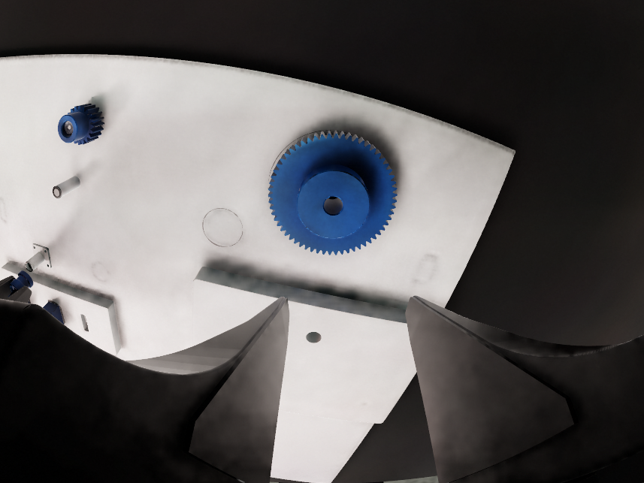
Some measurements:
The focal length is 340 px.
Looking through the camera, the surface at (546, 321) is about 22.4 cm away.
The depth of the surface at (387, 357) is 20.3 cm.
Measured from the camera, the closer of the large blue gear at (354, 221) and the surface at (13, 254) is the large blue gear at (354, 221).
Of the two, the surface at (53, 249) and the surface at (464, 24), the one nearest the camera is the surface at (464, 24).
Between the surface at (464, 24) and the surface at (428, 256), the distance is 12.9 cm.
